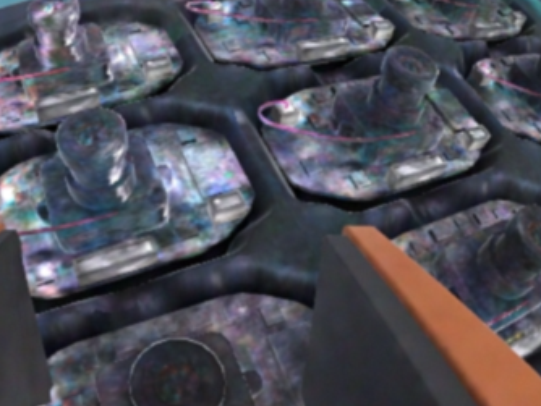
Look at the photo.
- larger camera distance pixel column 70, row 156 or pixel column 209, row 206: pixel column 209, row 206
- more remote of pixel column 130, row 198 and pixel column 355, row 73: pixel column 355, row 73
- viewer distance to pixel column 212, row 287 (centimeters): 9.9
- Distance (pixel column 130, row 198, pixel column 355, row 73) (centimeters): 8.4
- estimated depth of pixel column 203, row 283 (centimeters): 9.8
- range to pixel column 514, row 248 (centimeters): 9.2
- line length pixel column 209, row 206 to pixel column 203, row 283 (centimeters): 1.8
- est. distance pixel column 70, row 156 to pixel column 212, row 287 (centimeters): 3.9
